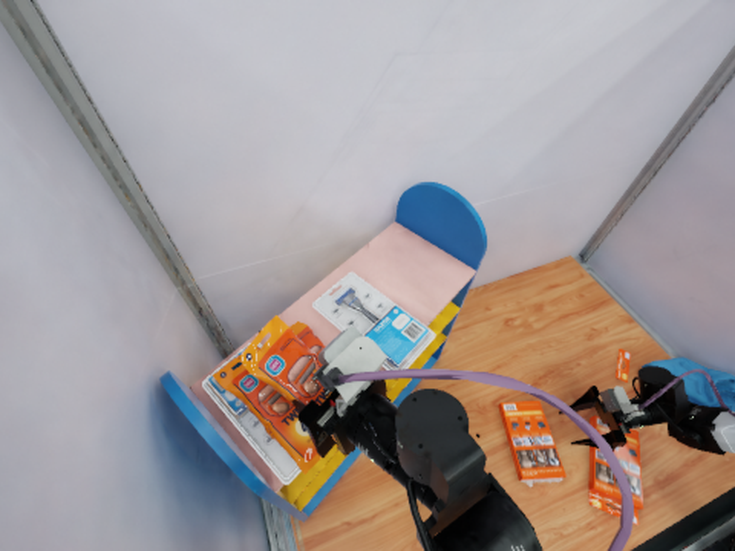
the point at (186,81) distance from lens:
16.8 inches
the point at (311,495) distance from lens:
26.3 inches
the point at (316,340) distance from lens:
21.6 inches
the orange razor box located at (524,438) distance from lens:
33.7 inches
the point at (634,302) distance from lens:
45.5 inches
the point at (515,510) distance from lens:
11.1 inches
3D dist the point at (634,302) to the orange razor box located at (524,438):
25.5 inches
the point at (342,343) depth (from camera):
12.6 inches
